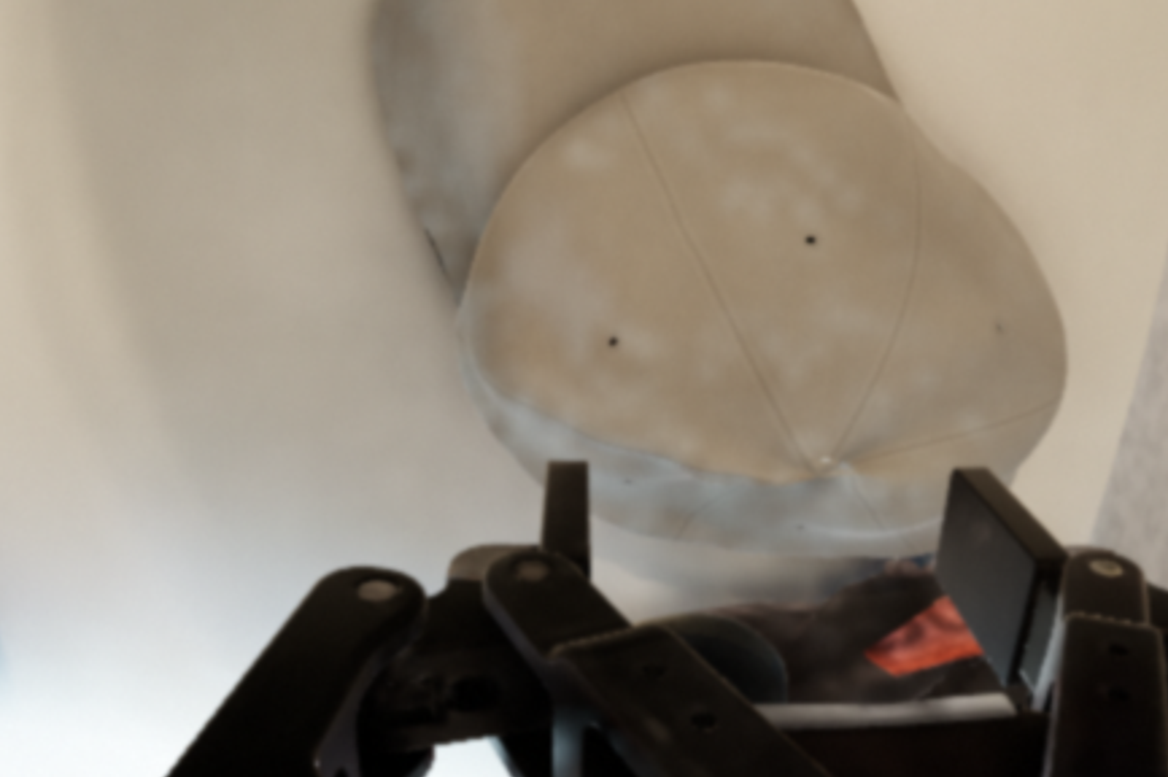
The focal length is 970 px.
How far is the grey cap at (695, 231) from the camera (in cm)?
29.7
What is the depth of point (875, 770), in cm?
8.2
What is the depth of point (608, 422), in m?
0.252
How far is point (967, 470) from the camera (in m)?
0.156
